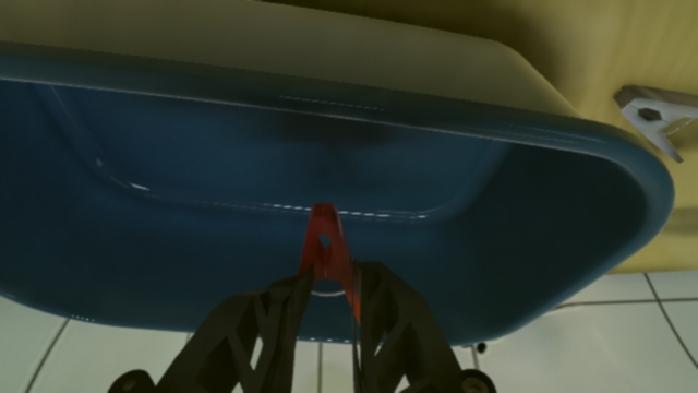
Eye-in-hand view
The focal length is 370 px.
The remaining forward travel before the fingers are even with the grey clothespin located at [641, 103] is two inches.
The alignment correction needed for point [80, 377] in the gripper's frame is six inches left and five inches down.
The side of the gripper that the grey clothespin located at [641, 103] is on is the right.
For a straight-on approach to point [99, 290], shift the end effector five inches left and two inches down.
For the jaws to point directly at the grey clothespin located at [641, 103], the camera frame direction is up.
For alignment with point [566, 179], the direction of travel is right.
